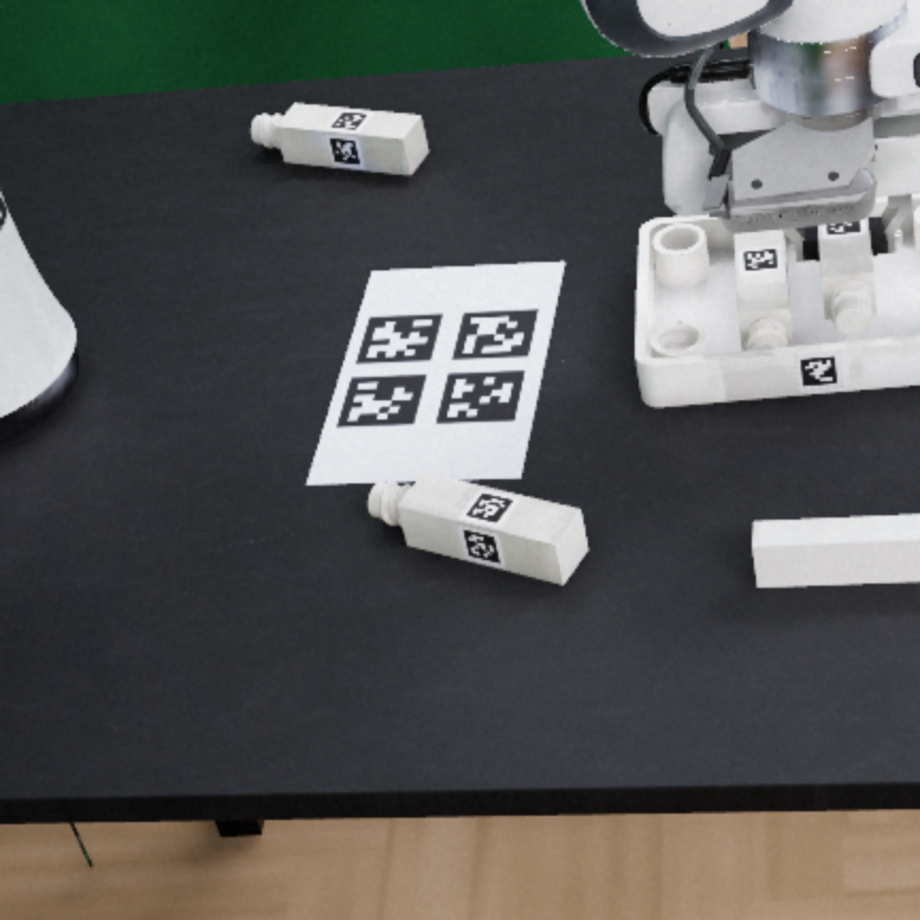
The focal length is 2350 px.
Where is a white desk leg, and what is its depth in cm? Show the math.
Position in the image: (354, 148)
Edges: (251, 127), (428, 146)
Span in the image = sqrt((428 - 251)**2 + (146 - 127)**2) = 178 px
Actual span ~ 12.9 cm
Distance = focal length * actual span / span in the image = 2350 * 12.9 / 178 = 170.3 cm
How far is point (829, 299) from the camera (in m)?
1.346
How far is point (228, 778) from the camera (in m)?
1.192
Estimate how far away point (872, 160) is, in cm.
130.0
